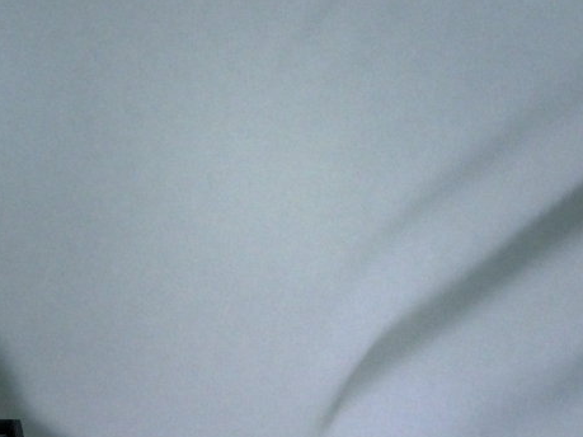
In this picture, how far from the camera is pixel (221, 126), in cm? 35.2
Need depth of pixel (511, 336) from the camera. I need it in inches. 13.4
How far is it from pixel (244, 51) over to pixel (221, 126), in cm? 3.5
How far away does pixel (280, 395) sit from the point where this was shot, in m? 0.365
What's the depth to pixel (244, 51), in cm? 34.6
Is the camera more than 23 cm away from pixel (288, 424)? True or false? True
